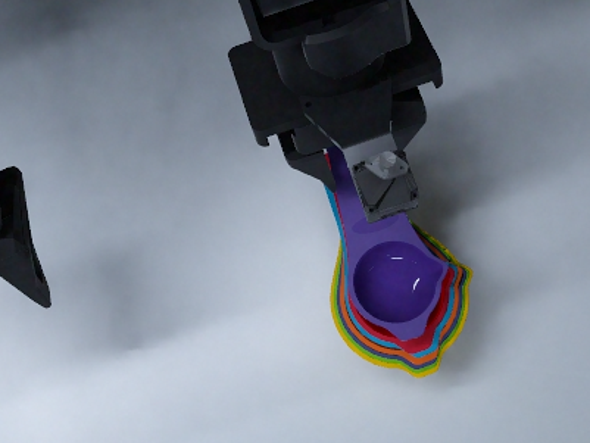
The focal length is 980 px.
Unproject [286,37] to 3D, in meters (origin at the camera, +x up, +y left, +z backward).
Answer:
(0.086, 0.004, -0.458)

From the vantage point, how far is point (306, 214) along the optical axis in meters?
0.67

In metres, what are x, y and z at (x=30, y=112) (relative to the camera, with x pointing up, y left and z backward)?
(0.078, 0.190, -0.706)

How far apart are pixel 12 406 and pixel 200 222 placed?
177 millimetres

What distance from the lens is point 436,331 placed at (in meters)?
0.58

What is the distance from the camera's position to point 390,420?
0.64 m

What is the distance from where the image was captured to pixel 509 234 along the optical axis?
651 millimetres

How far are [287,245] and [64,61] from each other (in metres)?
0.21

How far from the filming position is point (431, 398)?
2.091ft

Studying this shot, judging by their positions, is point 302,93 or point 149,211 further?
point 149,211

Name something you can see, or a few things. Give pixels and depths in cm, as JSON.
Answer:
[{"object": "orange measuring cup", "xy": [434, 355], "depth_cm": 58.3}]

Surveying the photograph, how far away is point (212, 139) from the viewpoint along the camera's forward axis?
2.255 feet

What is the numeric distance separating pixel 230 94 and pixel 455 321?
0.23 metres

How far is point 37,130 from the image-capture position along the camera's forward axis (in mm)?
703

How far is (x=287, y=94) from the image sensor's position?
0.51 m

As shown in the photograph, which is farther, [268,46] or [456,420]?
[456,420]

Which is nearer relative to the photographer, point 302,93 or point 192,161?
point 302,93

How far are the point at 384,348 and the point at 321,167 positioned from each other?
4.85 inches
